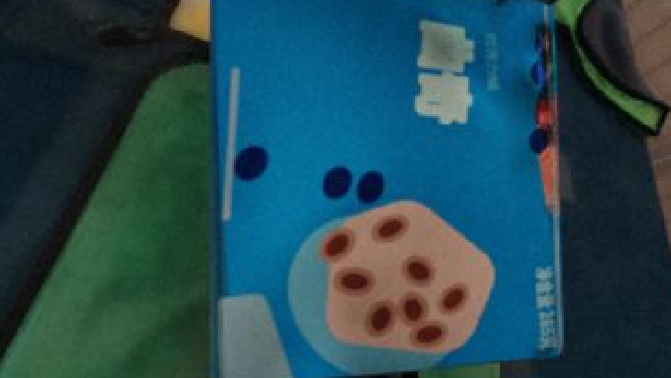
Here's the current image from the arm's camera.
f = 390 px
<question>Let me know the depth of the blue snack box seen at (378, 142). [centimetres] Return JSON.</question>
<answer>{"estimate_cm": 14.4}</answer>
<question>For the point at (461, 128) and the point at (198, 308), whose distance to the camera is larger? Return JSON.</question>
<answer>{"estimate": "point at (198, 308)"}</answer>
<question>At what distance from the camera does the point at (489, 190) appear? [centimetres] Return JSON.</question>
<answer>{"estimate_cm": 15.4}</answer>
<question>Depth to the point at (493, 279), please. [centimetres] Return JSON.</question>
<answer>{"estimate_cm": 15.3}</answer>
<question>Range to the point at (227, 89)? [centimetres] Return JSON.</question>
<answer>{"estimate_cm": 13.3}</answer>
